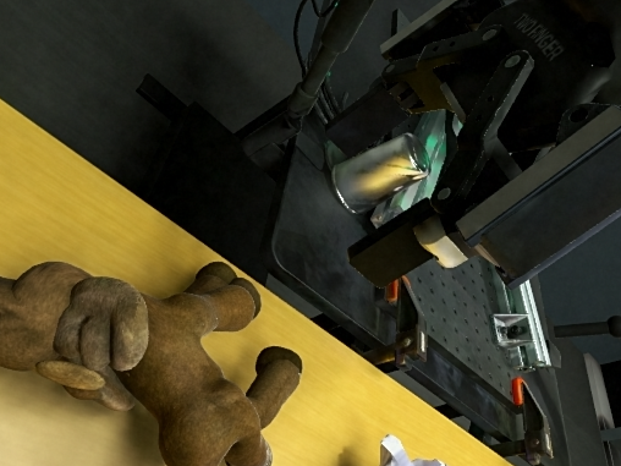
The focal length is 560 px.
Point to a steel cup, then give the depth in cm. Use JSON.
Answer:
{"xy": [377, 182], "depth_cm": 57.0}

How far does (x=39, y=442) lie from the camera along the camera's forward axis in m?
0.297

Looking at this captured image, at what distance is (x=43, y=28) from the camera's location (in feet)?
4.299

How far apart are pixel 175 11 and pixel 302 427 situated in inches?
61.62

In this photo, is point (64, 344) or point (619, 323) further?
point (619, 323)

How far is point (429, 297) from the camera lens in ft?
2.093

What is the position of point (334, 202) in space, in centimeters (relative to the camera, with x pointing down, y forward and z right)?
(-3.3, 58.5, 2.5)

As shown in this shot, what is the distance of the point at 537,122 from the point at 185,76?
156.2 cm

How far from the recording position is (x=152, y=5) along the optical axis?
5.346ft

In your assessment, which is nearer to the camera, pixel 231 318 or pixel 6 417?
pixel 6 417

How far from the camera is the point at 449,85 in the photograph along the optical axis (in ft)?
0.744

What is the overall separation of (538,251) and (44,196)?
29.3 centimetres

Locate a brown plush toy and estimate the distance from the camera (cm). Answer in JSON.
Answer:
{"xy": [108, 324], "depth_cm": 25.7}

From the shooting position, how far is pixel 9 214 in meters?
0.327

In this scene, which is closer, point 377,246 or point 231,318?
point 377,246

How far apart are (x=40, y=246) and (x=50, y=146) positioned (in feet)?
0.230

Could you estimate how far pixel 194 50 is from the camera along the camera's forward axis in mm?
1702

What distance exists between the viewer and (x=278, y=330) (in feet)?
1.500

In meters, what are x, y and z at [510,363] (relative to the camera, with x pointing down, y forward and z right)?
(0.173, 0.739, 0.266)
